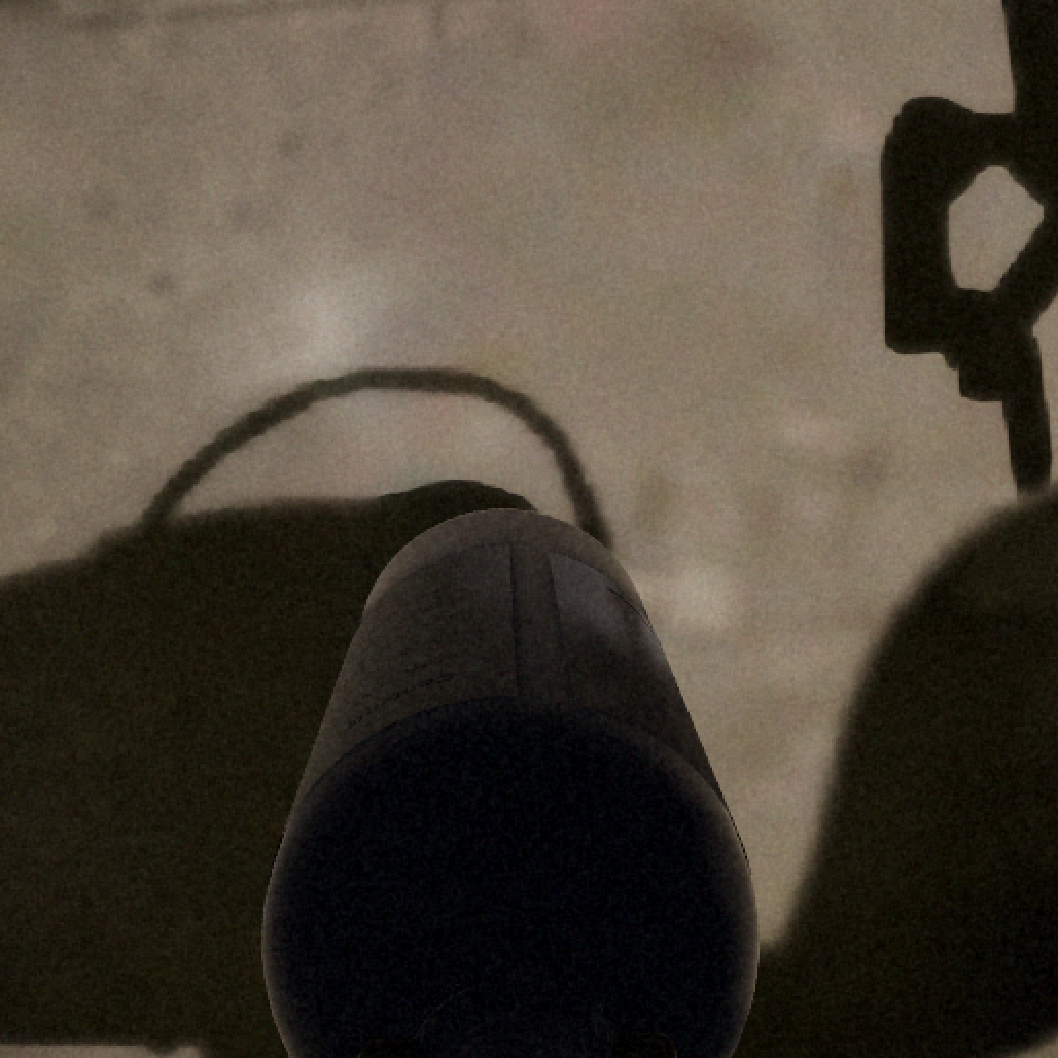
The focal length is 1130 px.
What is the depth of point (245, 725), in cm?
33.8
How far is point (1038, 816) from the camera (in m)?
0.338
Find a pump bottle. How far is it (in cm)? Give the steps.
Position in the image: (562, 733)
Edge pixels: (286, 822), (728, 807)
Size in the image = sqrt((728 - 286)^2 + (822 - 807)^2) = 442 px
True size ≈ 6.1 cm
Depth = focal length * true size / size in the image = 1130 * 6.1 / 442 = 15.6 cm
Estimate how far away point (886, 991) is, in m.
0.350
